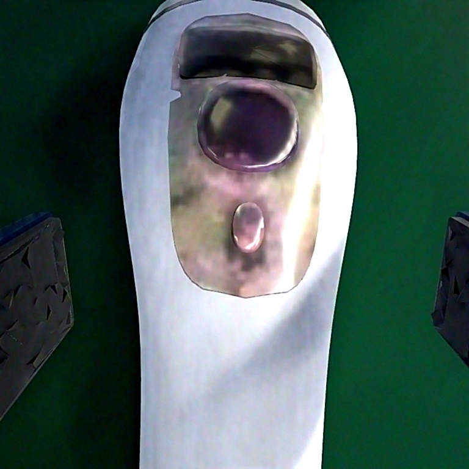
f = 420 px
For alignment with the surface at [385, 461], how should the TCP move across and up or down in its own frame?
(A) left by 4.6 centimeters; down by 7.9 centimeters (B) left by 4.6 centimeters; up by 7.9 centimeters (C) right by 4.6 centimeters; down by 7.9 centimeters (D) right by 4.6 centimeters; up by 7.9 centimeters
C
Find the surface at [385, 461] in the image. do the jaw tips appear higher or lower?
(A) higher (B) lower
A
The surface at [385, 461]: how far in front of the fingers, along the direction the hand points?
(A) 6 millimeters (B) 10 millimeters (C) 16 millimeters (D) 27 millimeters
D
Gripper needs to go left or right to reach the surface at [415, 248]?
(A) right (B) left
A
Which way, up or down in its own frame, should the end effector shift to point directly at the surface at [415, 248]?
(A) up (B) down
B
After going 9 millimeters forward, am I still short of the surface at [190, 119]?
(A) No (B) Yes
B
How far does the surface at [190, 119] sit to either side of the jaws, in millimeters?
Left by 15 millimeters.
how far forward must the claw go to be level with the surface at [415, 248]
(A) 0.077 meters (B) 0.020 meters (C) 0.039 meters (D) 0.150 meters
A
